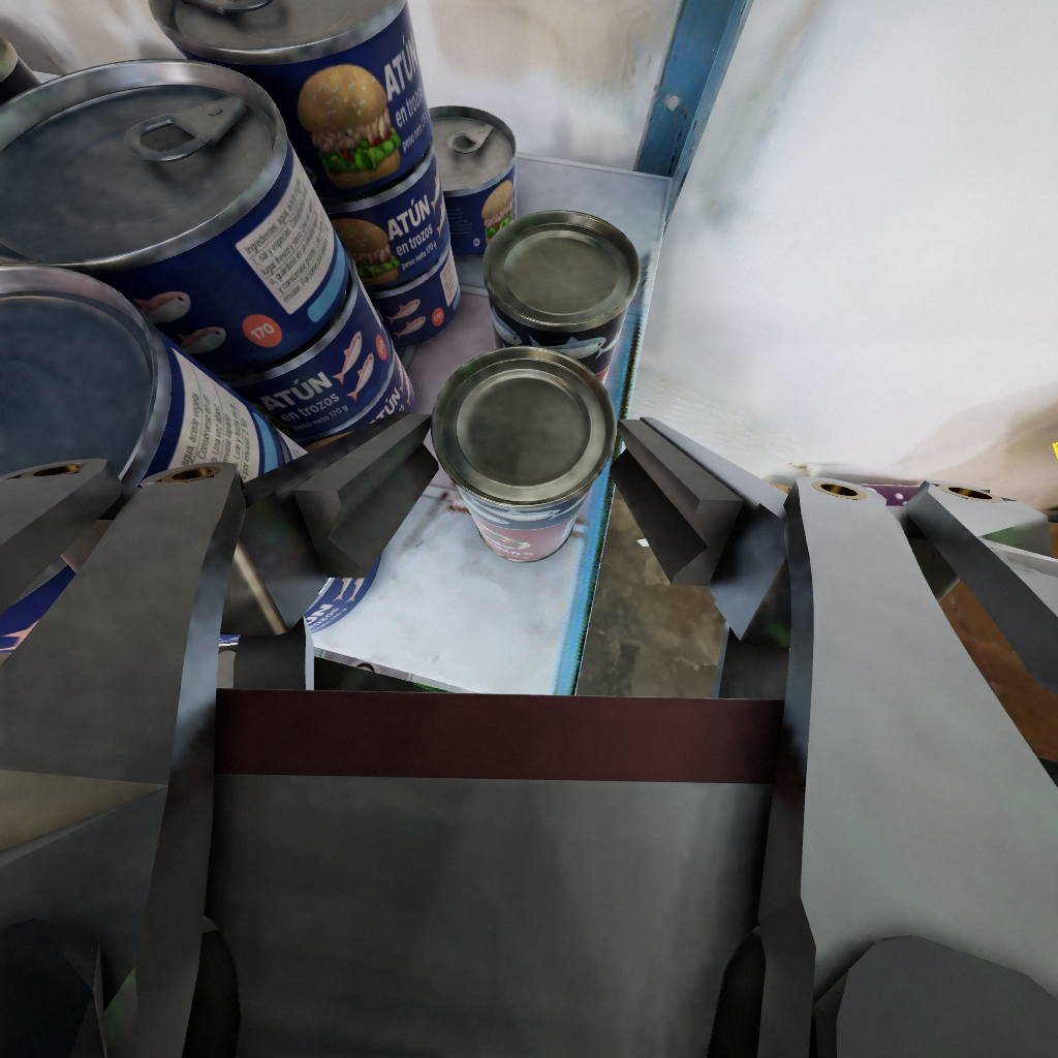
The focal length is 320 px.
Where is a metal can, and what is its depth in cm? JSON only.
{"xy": [511, 448], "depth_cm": 9.5}
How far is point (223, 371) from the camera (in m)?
0.110
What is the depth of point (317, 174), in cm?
12.9
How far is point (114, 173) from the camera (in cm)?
9.2
